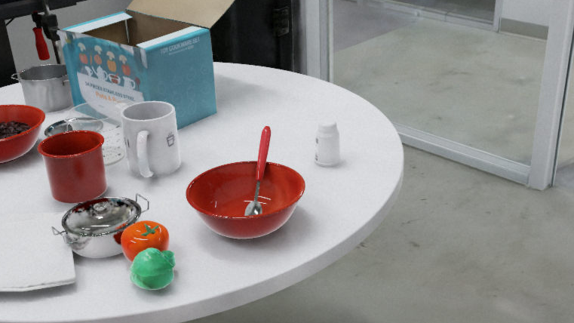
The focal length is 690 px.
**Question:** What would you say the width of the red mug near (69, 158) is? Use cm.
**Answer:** 7.9 cm

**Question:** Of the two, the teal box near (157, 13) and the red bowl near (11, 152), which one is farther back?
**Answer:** the teal box

